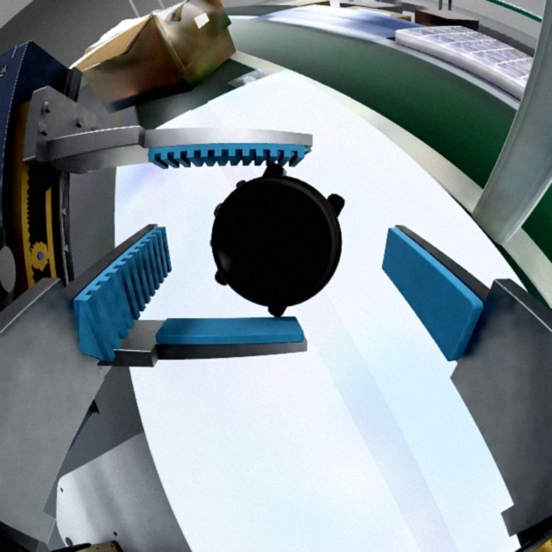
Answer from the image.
The depth gap between the black watch case at (256, 244) and the farther white compartment tray at (448, 45) is 23 cm.
From the lens, the brown cardboard box at (184, 53) is about 38 cm away.
Measured in 3D, the distance from the brown cardboard box at (184, 53) to the surface at (461, 88) is 50 cm.
The photo places the surface at (18, 448) at a depth of 2 cm.
